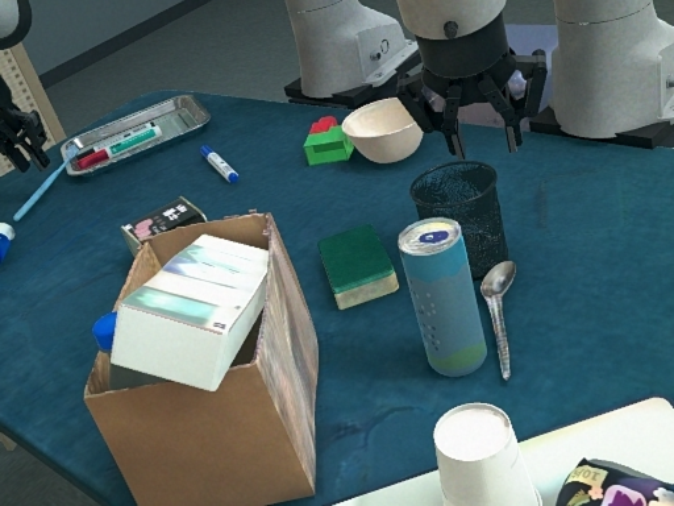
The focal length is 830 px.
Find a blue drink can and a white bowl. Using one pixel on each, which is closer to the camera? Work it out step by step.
Blue drink can: pixel (457, 332), depth ≈ 71.5 cm
White bowl: pixel (378, 137), depth ≈ 107.7 cm
Comparison: 71.5 < 107.7
Answer: blue drink can
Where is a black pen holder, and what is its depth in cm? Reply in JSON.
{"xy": [486, 202], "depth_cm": 81.8}
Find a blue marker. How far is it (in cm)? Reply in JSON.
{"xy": [219, 162], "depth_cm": 123.5}
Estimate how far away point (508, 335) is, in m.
0.77
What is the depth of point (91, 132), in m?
1.49
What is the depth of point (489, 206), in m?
0.82
